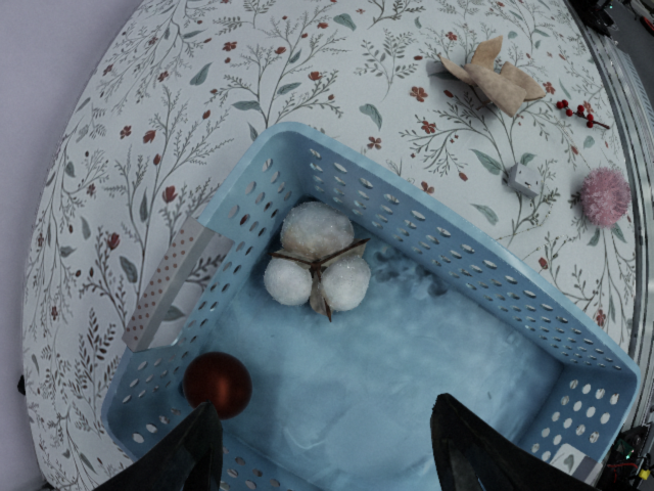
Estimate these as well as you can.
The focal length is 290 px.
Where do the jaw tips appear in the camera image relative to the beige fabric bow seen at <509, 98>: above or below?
The jaw tips appear below the beige fabric bow seen at <509, 98> in the camera image.
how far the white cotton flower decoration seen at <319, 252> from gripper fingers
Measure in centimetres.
That's about 11.0 centimetres.
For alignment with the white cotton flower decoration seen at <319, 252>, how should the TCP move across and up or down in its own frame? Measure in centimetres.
Go 0.1 centimetres left and 1.5 centimetres up.
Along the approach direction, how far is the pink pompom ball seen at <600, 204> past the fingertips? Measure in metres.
That'd be 0.109 metres.
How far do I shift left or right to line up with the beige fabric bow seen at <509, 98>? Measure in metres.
Just about 0.145 metres right.
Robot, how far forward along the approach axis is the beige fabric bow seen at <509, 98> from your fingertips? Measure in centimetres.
About 14.3 centimetres.
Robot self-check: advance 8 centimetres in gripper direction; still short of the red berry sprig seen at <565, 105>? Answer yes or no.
yes
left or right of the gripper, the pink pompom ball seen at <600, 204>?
Going by the photo, right.
